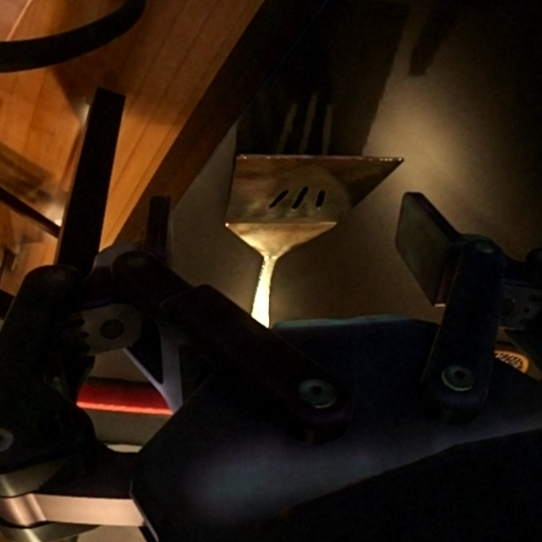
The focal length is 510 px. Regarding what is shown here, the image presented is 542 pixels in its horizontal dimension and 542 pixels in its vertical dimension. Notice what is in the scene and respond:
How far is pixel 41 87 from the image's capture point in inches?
39.94

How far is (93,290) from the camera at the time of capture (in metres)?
0.114

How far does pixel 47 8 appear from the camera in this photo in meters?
0.842

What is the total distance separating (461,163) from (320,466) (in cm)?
18.4

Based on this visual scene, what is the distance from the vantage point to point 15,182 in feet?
4.215

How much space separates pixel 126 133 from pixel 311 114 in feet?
3.546

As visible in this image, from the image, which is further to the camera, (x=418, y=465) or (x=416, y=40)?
(x=416, y=40)

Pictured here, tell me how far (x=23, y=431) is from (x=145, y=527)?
26 mm

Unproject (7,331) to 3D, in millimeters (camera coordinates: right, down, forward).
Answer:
(-51, 13, 89)

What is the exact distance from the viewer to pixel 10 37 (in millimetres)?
153

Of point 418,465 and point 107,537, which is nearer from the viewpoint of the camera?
point 418,465

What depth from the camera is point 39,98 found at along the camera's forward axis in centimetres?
104.1

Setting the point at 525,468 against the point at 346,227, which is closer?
the point at 525,468

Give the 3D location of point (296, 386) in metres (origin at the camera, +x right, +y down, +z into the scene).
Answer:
(0.004, 0.018, 0.080)

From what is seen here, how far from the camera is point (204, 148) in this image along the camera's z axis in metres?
0.216

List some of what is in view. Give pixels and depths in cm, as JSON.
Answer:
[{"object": "metal spatula", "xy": [272, 225], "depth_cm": 24.6}]

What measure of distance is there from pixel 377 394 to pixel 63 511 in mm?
57

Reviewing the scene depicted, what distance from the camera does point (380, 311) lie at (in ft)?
1.138
